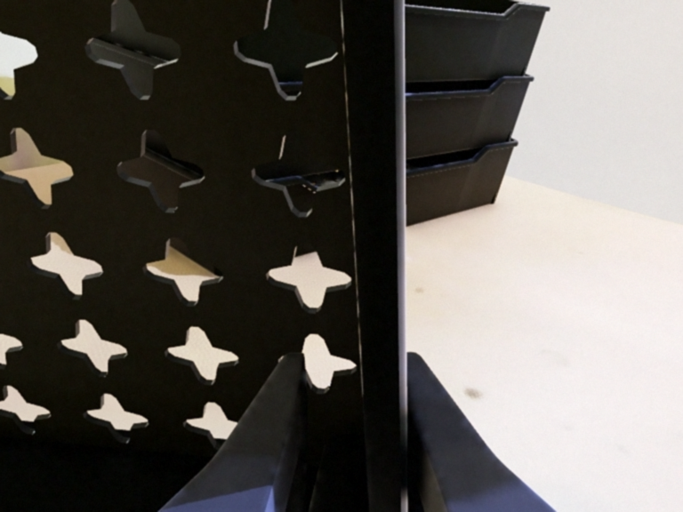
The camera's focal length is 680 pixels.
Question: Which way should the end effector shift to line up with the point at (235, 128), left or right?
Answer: left

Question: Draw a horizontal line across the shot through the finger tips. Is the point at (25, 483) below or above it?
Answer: below

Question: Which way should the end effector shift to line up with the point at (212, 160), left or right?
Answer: left

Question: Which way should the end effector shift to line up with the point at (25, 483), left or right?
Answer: left

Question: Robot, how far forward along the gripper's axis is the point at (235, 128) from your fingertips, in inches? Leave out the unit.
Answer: 1.1

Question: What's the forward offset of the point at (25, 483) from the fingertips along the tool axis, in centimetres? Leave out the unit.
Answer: 2.3

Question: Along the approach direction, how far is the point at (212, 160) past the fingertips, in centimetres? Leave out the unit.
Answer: 2.8

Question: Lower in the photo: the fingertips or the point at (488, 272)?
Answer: the fingertips

